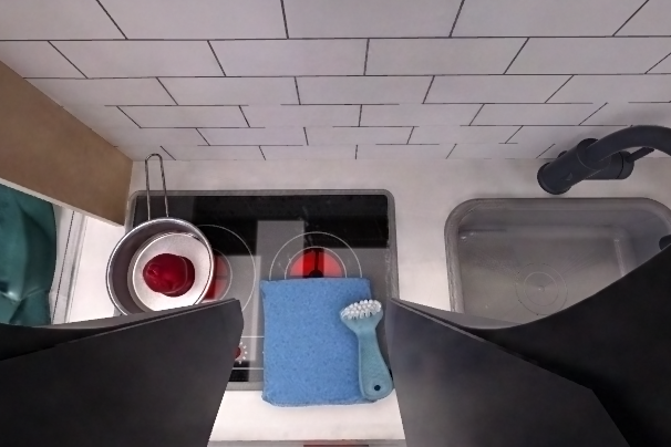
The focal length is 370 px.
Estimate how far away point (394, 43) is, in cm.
23.4
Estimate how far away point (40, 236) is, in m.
0.890
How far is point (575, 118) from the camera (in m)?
0.327
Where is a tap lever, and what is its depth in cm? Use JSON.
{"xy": [628, 158], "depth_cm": 34.9}
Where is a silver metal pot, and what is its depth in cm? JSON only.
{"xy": [117, 277], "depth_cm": 35.3}
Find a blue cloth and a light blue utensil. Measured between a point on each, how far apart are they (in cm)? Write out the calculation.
Blue cloth: at (311, 320), depth ≈ 35.7 cm
Light blue utensil: at (368, 361), depth ≈ 34.3 cm
Offset in the image plane ≈ 6.3 cm
Depth offset = 35.7 - 34.3 = 1.4 cm
Distance = √(offset in the image plane² + depth offset²) = √(6.3² + 1.4²) = 6.5 cm
